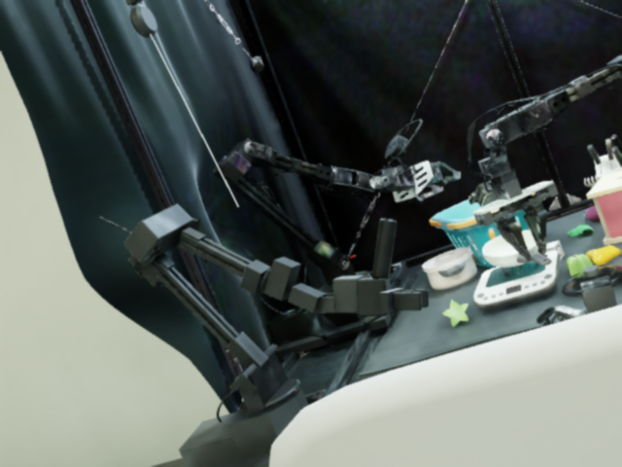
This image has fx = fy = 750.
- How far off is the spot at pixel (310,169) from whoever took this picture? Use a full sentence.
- The spot at pixel (310,169) is at a depth of 1.59 m.
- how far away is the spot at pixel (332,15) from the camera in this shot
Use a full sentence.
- The scene depth at the spot at pixel (332,15) is 1.92 m.
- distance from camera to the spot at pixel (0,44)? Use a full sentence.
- The distance from the camera to the spot at pixel (0,44) is 1.12 m.
